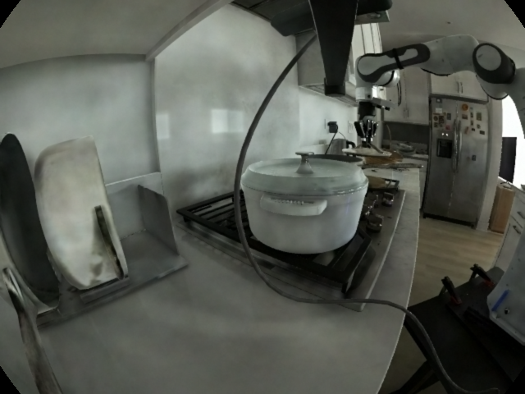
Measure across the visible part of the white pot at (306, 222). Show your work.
Real size ≈ 19.2 cm
Edges: (248, 217), (359, 219)
Size in pixels = sqrt((359 - 248)^2 + (219 - 217)^2) = 111 px
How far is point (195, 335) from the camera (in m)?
0.24
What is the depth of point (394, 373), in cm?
74.7
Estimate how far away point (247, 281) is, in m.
0.35
